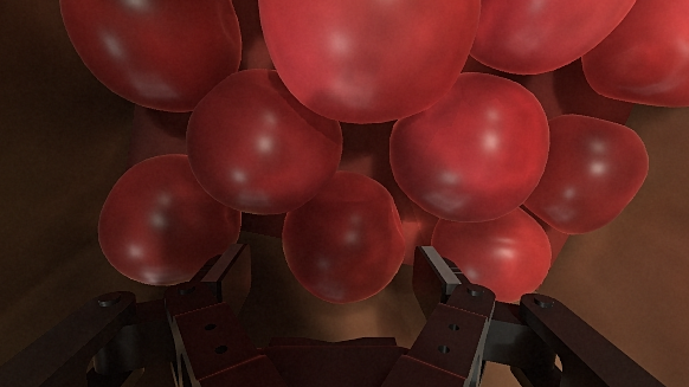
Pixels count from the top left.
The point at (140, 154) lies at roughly 0.20 m from the camera.
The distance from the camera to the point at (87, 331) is 0.08 m.
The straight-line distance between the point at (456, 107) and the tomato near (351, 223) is 0.06 m.
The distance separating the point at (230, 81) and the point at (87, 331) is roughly 0.10 m.
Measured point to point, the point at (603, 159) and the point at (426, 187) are 0.08 m apart.
